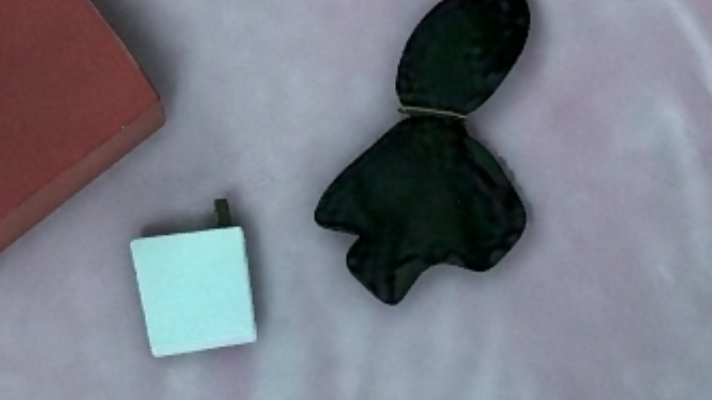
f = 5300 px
Q: Determine whether the white power adapter located at (174, 279) is positioned at a distance of less than 1m from the camera. Reply YES or NO.
A: NO
Q: What is the distance between the camera and pixel (631, 272) in metres? A rough figure will do.
A: Roughly 2.4m.
Q: depth from camera for pixel (261, 381)
Give it in metres. A rough figure will do.
A: Somewhere near 2.4m.
Q: Give an estimate of the distance between pixel (418, 58) and pixel (1, 255). Give it in metres. A rough figure will do.
A: About 0.2m.
Q: Measure the white power adapter located at (174, 279) to pixel (631, 272), straight line. Give it in metres. A rough figure will do.
A: approx 0.2m
Q: What distance is pixel (458, 189) from the camera at in metres? A rough figure will do.
A: Roughly 2.4m from the viewpoint.
